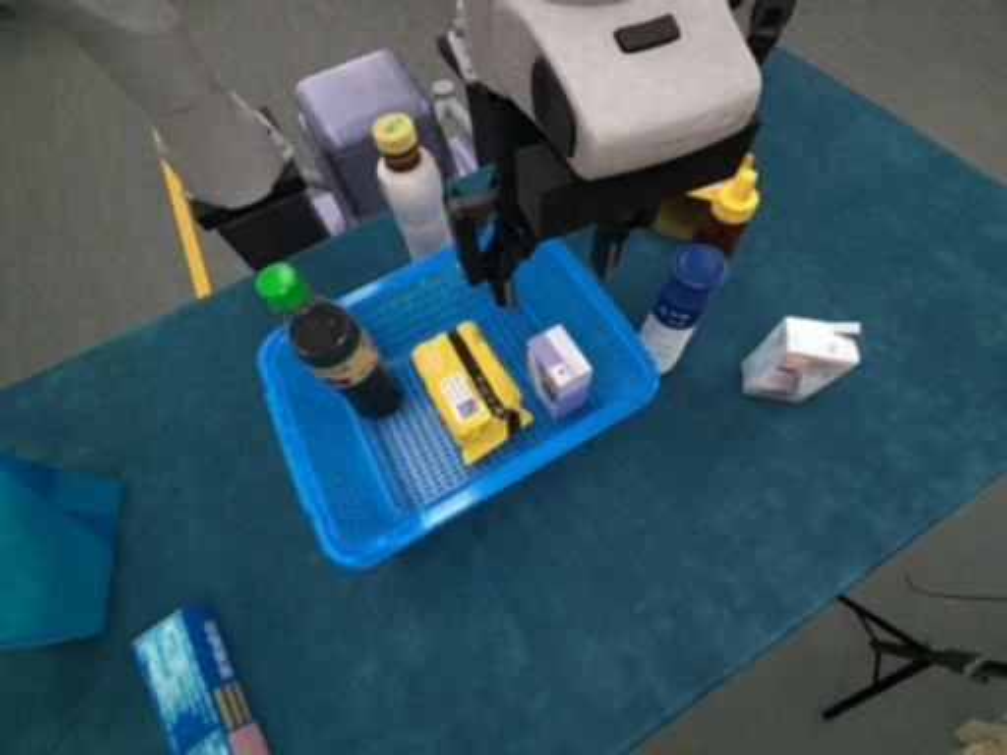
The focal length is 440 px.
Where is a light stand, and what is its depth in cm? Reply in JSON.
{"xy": [960, 665], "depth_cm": 72.2}
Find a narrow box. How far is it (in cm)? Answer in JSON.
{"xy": [179, 663], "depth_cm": 40.6}
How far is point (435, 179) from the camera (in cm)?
46.6
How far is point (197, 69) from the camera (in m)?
0.552
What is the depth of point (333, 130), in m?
0.724
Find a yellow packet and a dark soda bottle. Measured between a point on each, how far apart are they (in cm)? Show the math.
Yellow packet: pixel (480, 392), depth: about 48.1 cm
Dark soda bottle: pixel (321, 343), depth: about 36.9 cm
Gap in the image plane: about 13.5 cm
Depth gap = 48.1 - 36.9 = 11.2 cm
Distance = sqrt(gap in the image plane^2 + depth gap^2) = sqrt(13.5^2 + 11.2^2) = 17.5 cm
